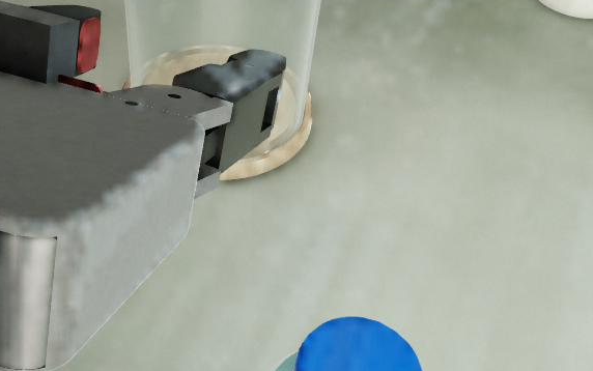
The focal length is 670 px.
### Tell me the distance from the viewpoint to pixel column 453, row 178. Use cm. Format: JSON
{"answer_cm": 57.5}

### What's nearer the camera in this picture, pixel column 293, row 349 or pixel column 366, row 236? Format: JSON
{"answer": "pixel column 293, row 349"}

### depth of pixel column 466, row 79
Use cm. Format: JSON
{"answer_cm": 67.8}

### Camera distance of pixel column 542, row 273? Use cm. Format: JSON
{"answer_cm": 51.4}

